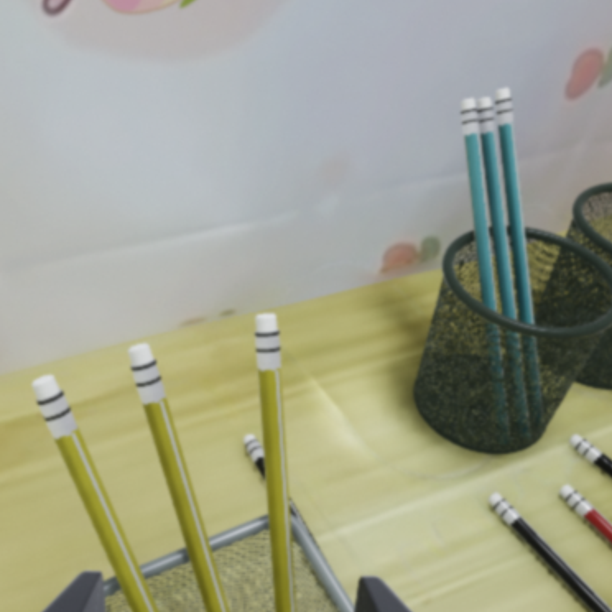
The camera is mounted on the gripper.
Query: Of the round mesh holder seen at (607,349) and the yellow pencil seen at (160,418), which one is farther from the camera?
Options: the round mesh holder | the yellow pencil
Result: the round mesh holder
Query: Find which of pixel (601,574) and pixel (278,607) lies farther from the camera.
Options: pixel (278,607) | pixel (601,574)
Result: pixel (601,574)
Query: I'd like the distance from the camera to pixel (245,449).
Options: 0.186 m | 0.740 m | 0.371 m | 1.475 m
Result: 0.371 m
Query: Say the depth of pixel (84,428).
Options: 0.196 m | 0.370 m | 0.104 m
Result: 0.370 m
Query: What's the depth of pixel (214,449) in this frame?
Options: 3.888 m | 0.808 m | 0.369 m | 1.773 m
Result: 0.369 m
Query: From the camera, how far is pixel (487,551)?
Options: 0.339 m | 0.546 m
Result: 0.339 m
Query: Distance, pixel (214,449) to pixel (278,607)?
Options: 0.322 m | 0.148 m
Result: 0.148 m
